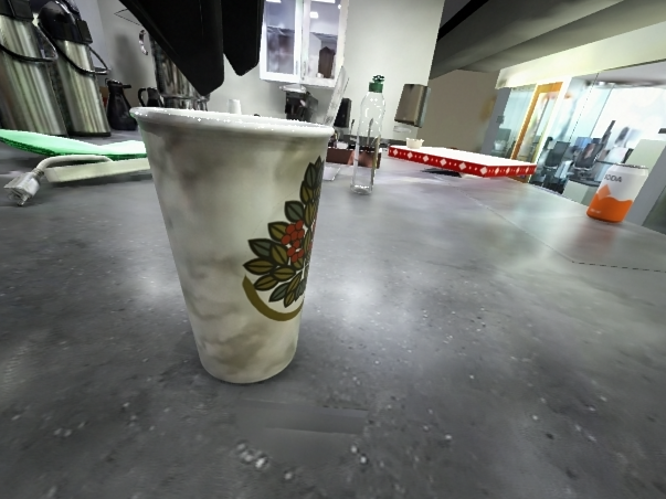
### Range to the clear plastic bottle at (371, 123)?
Around 639 millimetres.

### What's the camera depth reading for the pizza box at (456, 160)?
Around 1213 millimetres.

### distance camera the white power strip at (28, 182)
Around 419 millimetres.

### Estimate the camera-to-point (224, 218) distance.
Around 126 millimetres.

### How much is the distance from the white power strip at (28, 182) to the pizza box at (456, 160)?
Around 1239 millimetres.

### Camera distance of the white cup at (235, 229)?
Around 129 millimetres.

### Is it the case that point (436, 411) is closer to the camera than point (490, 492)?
No.

